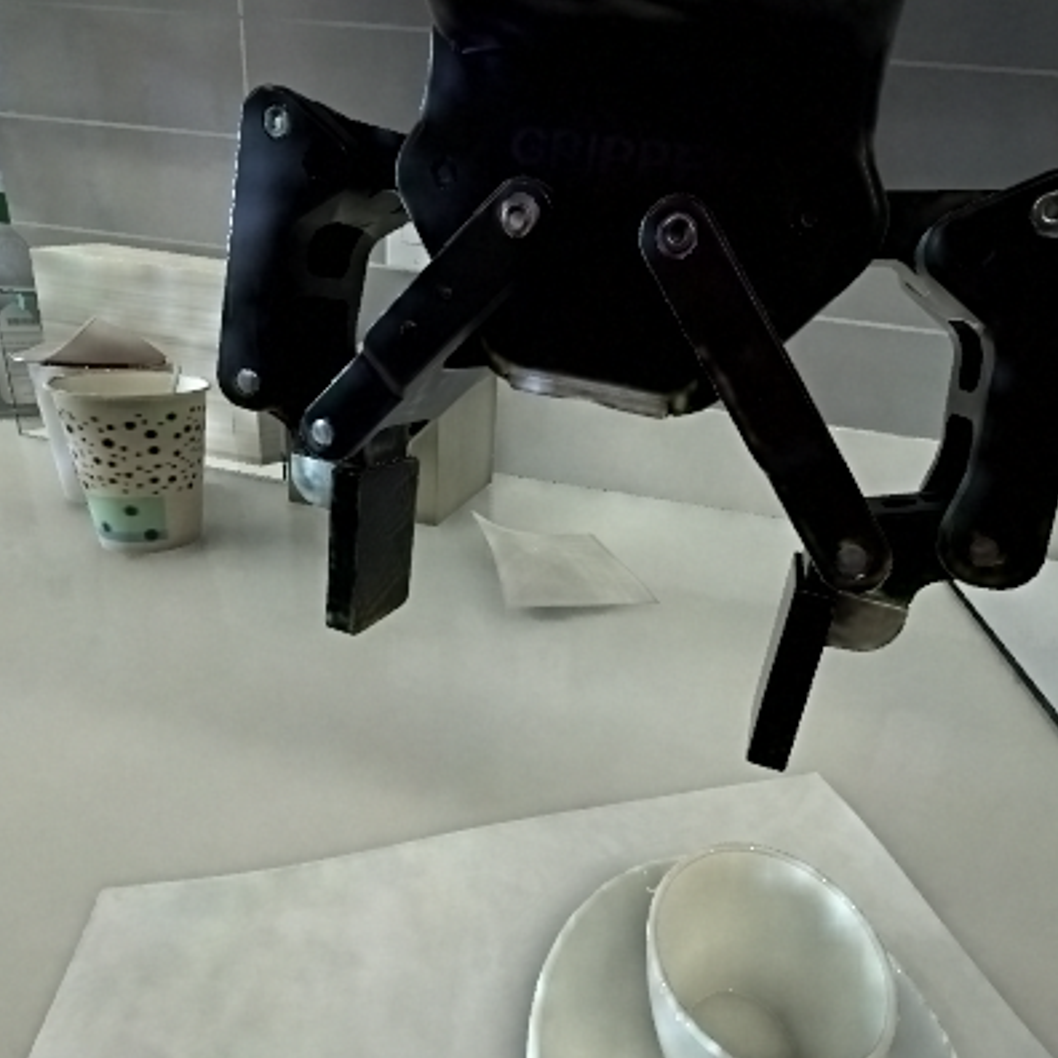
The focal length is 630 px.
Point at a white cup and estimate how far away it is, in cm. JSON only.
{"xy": [813, 1035], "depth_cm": 17.7}
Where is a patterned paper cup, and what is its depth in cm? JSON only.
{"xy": [153, 463], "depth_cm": 41.5}
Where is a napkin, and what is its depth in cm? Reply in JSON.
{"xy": [586, 583], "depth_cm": 44.8}
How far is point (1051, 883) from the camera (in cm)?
26.0
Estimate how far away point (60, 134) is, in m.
0.673
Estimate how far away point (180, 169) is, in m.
0.663
